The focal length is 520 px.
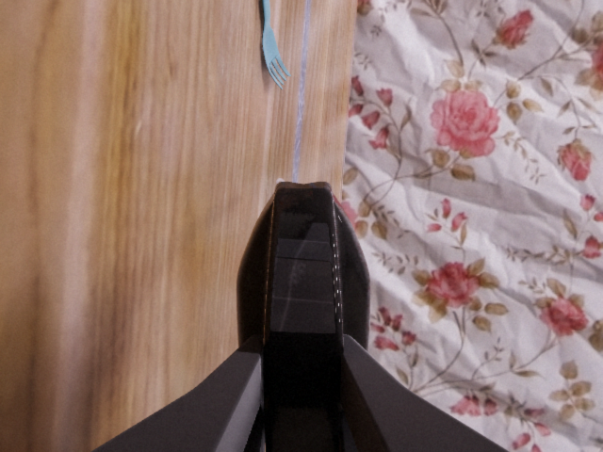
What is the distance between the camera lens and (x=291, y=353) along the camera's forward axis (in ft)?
0.303

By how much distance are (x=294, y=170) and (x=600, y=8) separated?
43.8 cm

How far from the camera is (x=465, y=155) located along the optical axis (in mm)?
623

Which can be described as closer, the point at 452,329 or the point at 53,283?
the point at 53,283

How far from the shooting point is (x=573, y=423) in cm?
61.7

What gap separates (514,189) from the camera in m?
0.612

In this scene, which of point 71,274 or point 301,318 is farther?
point 71,274

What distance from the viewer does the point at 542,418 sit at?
0.629m

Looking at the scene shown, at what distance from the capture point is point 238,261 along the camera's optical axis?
0.930 ft

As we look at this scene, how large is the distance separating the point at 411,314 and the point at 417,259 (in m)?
0.069

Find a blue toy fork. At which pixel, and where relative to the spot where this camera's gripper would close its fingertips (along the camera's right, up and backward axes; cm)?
(268,43), offset (-1.8, 13.3, -18.7)

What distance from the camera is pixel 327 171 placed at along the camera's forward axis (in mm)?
537

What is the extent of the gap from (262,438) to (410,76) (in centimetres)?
60.1

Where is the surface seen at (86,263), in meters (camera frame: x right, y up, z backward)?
(-0.062, -0.011, -0.150)

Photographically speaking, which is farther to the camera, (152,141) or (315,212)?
(152,141)

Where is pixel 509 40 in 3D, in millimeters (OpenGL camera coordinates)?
(246, 219, -617)

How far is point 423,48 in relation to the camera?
2.110 feet

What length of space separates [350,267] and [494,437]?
2.078ft
